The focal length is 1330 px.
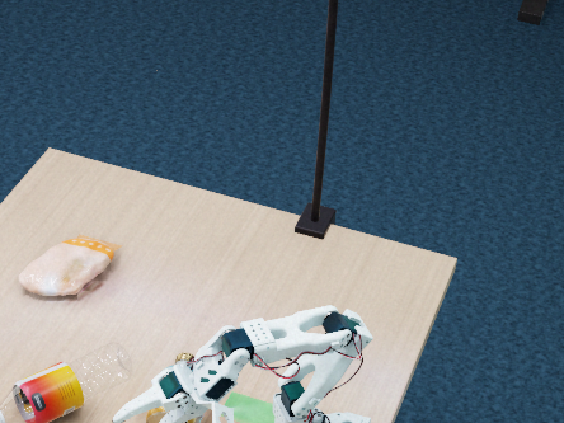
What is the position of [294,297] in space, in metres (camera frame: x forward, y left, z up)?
(2.031, -0.018, -0.132)

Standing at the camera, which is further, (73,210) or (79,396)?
(73,210)

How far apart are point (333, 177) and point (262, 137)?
242 millimetres

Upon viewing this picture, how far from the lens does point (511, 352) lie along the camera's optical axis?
2.96m

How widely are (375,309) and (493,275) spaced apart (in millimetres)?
1198

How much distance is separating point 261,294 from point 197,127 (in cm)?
157.7

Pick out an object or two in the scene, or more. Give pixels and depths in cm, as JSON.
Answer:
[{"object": "plastic bottle", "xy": [22, 409], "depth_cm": 176.1}]

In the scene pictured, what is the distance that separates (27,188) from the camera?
7.223 ft

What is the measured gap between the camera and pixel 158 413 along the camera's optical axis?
1.75 metres

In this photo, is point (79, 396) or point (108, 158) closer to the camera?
point (79, 396)

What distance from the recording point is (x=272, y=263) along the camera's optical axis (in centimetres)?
209.0

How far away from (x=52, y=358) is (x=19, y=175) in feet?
4.98

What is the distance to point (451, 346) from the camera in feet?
9.73

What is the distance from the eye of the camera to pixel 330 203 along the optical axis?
333.9 centimetres

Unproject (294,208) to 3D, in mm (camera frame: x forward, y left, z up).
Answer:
(3315, -30, 6)

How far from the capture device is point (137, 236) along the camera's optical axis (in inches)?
83.55

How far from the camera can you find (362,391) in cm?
188.5

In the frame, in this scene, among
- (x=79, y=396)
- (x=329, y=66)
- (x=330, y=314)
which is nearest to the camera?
(x=330, y=314)
